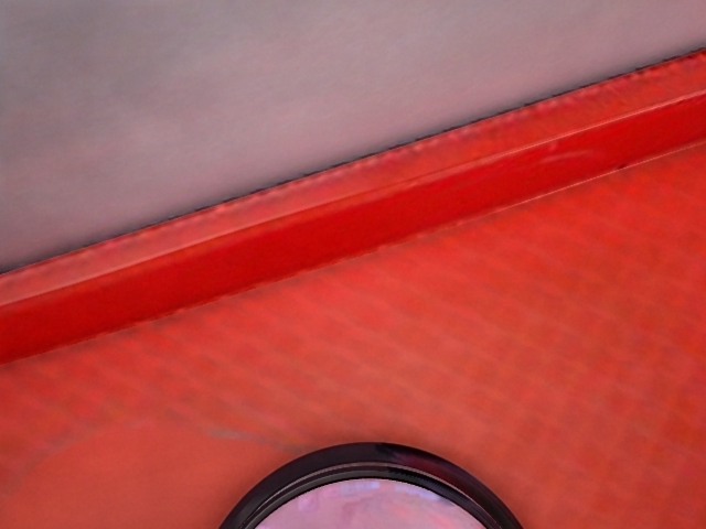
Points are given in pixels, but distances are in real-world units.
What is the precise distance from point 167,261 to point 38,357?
46 millimetres

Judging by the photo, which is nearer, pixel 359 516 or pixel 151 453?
pixel 359 516

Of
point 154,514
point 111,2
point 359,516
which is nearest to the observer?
point 111,2

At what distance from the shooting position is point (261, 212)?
19.9 cm

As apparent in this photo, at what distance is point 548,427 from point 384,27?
11.2 centimetres

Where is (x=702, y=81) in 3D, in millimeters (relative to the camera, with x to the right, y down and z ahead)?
(94, -49, 204)

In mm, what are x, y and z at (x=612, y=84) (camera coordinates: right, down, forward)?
(70, -49, 204)

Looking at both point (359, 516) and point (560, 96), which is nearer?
point (359, 516)

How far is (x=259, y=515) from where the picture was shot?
0.170 metres

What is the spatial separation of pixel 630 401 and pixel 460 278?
0.055m

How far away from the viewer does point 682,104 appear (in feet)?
0.670

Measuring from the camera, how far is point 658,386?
0.653 ft

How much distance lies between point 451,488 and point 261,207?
0.279 ft

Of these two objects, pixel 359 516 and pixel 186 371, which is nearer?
pixel 359 516

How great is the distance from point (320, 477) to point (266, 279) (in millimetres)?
60

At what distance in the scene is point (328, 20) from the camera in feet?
0.451

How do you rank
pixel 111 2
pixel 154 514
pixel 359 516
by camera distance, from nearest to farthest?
pixel 111 2 → pixel 359 516 → pixel 154 514

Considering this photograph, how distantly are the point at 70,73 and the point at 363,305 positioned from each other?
4.08 inches

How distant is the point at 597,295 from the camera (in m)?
0.205

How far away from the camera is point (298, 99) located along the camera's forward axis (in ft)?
0.532

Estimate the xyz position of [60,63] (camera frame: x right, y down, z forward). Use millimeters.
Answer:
(-48, -33, 124)

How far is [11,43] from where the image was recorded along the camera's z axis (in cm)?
11.6

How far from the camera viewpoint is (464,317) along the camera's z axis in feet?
0.673
